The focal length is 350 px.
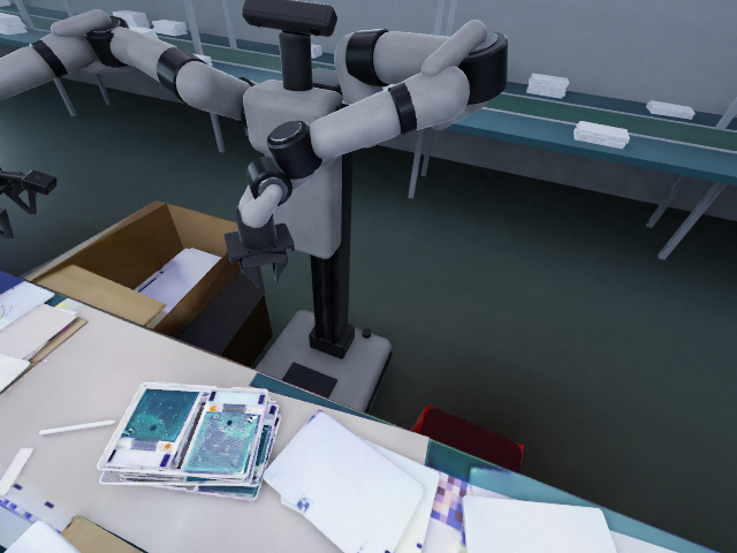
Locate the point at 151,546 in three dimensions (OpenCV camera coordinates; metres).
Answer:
(-0.345, 0.429, 0.563)

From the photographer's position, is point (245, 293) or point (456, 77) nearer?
point (456, 77)

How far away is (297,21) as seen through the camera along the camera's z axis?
2.011 ft

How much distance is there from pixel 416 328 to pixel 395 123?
1.48 metres

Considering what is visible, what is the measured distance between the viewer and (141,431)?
635 millimetres

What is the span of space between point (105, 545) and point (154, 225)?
3.767 feet

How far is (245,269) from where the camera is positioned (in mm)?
566

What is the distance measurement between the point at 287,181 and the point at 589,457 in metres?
1.62

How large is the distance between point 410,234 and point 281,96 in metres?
1.85

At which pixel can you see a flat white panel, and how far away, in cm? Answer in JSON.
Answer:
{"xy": [333, 502], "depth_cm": 59.6}

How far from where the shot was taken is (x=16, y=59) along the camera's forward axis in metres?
0.68

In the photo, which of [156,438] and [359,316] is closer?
[156,438]

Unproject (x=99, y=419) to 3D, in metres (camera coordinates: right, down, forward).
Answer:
(-0.532, 0.284, 0.701)

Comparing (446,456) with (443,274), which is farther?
(443,274)

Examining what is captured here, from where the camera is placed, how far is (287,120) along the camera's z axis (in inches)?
27.48

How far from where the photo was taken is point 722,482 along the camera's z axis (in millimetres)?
1394

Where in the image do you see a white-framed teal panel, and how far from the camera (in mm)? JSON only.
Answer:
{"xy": [226, 444], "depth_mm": 616}

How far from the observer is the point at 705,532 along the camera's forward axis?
1265 millimetres

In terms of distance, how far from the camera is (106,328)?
33.85 inches
